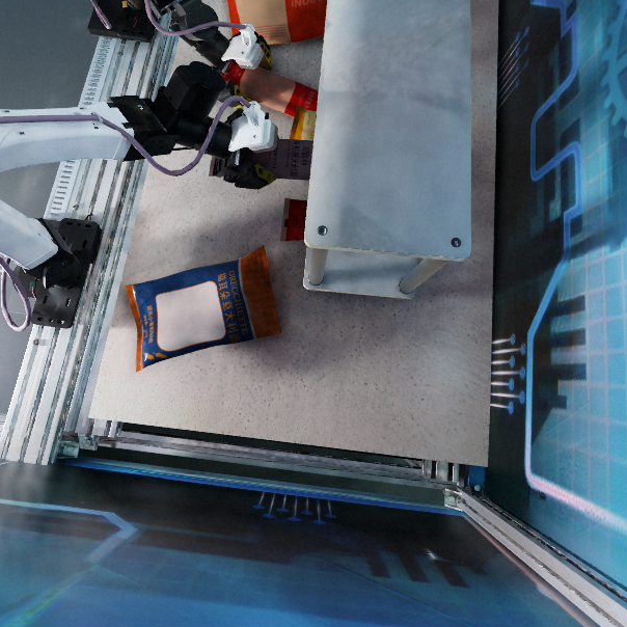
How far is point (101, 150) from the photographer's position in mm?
589

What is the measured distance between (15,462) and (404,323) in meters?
0.706

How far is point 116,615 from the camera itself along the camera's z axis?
16.49 inches

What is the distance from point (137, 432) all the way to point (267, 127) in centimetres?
60.2

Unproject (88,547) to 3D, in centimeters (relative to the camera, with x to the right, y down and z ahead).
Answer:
(-23.2, 23.5, 54.2)

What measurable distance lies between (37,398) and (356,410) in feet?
1.844

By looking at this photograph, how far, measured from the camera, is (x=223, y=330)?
82.8 centimetres

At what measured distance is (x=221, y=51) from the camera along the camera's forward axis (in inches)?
33.14

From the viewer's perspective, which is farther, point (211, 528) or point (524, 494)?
point (524, 494)

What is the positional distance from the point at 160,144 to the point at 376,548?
60.6 centimetres

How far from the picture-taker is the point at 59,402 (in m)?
0.870

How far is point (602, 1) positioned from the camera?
1.944 ft

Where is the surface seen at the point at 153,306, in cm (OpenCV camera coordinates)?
(-28.3, -2.0, 85.3)

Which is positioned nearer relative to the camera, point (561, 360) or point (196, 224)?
point (561, 360)

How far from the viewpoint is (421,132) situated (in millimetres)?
570

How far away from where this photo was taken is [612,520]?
53.0cm

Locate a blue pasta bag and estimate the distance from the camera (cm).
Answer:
(174, 322), 83.6 cm

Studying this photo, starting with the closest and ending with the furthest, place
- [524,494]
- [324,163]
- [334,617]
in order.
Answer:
[334,617]
[324,163]
[524,494]
